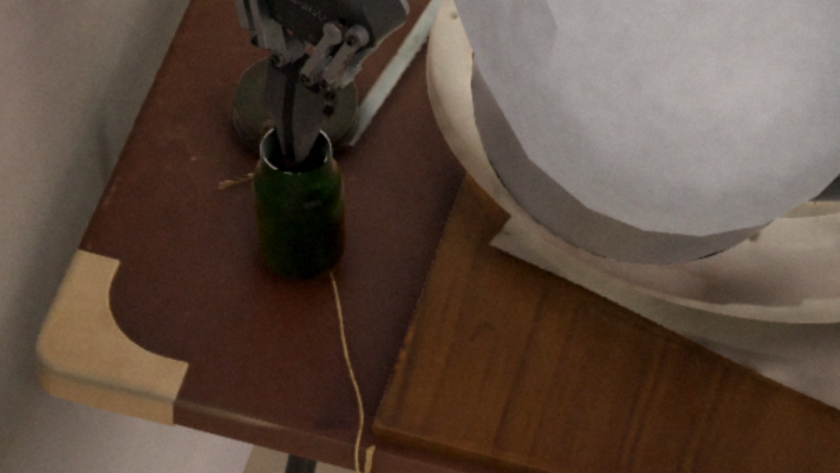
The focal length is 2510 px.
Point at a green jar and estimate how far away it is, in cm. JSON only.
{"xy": [303, 239], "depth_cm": 129.0}
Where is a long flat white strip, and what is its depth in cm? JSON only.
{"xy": [386, 76], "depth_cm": 141.6}
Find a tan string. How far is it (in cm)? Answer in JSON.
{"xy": [371, 449], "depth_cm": 125.2}
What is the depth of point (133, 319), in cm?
130.3
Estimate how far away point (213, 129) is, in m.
1.389
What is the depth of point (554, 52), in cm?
60.6
